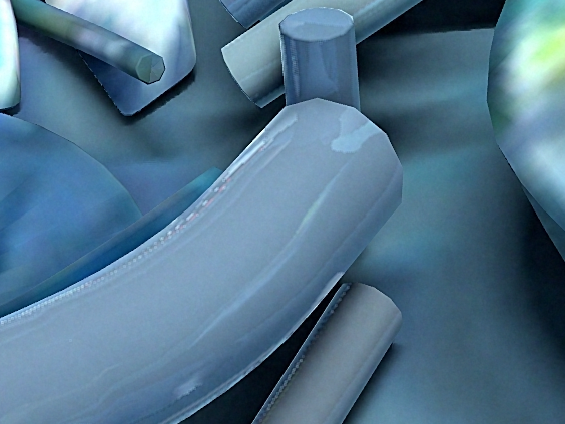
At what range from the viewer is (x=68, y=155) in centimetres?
48.7

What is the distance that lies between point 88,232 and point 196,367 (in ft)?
0.255

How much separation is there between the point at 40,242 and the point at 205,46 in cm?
5.4

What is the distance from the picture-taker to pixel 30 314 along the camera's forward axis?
15.50 inches

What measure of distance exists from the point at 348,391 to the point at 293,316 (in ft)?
0.080

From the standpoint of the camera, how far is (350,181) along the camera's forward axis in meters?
0.435

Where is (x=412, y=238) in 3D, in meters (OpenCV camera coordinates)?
(0.021, 0.004, 0.471)

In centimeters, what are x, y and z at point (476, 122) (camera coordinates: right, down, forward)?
(3.3, -1.5, 48.6)

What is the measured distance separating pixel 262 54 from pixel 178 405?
7.7 cm

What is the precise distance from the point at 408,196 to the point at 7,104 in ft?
0.243

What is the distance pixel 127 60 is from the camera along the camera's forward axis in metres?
0.477

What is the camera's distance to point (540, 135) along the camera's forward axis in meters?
0.426

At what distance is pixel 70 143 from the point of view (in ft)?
1.602

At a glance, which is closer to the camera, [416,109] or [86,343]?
[86,343]

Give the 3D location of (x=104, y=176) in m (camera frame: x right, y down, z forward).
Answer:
(-0.030, -0.006, 0.482)

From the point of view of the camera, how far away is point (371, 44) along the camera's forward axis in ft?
1.645

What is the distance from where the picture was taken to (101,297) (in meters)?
0.399

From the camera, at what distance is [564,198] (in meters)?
0.419

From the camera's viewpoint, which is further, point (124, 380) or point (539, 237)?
point (539, 237)

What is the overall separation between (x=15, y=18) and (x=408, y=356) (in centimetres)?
10.5
